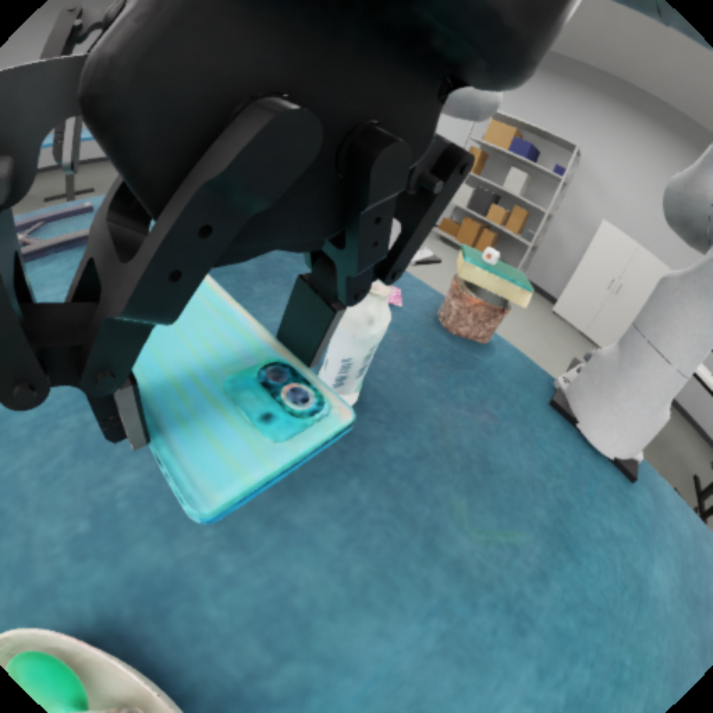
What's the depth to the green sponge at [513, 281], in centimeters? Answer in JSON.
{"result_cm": 36.6}
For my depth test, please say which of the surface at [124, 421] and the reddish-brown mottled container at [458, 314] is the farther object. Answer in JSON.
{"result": "reddish-brown mottled container at [458, 314]"}
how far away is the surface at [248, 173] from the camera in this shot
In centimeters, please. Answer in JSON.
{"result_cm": 3.9}
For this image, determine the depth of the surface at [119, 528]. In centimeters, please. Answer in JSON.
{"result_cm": 13.7}
